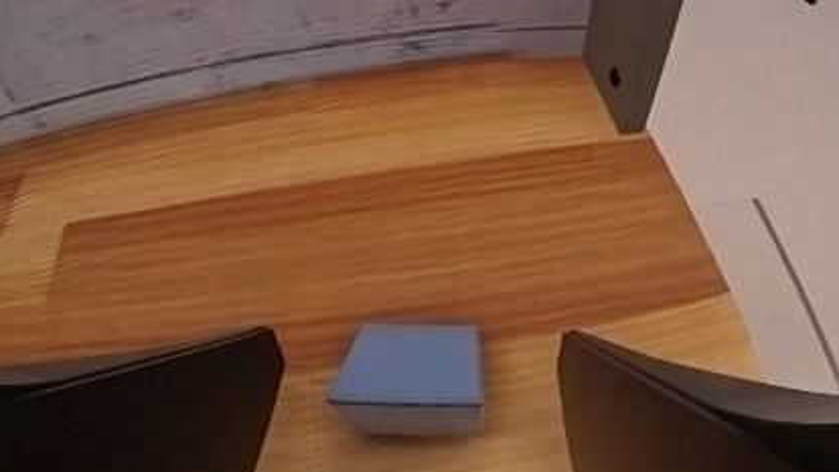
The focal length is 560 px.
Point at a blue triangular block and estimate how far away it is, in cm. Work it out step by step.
Position in the image: (440, 363)
Edge pixels: (334, 379), (482, 379)
Size in pixels = 482 - 334 = 148 px
True size ≈ 2.9 cm
Depth = focal length * true size / size in pixels = 560 * 2.9 / 148 = 11.0 cm
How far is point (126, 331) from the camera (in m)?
0.135
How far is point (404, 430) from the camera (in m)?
0.116
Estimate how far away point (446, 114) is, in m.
0.183
